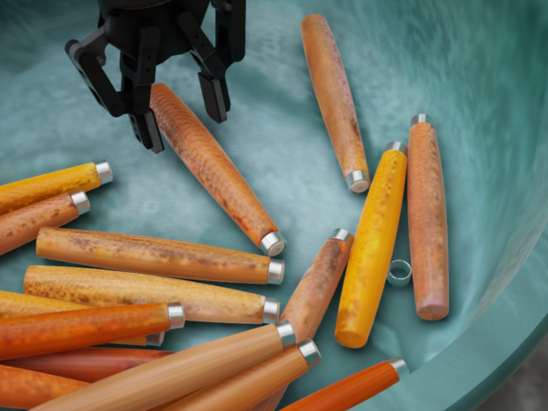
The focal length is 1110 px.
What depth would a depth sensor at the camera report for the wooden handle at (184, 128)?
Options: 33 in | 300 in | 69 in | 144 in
33 in
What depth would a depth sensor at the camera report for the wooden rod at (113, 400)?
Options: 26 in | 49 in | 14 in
26 in
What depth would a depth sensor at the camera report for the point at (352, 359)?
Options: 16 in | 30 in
30 in
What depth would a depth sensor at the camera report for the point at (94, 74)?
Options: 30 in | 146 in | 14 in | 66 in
30 in
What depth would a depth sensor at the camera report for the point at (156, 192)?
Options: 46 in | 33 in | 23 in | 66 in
33 in
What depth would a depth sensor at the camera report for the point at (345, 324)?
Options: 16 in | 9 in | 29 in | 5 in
29 in
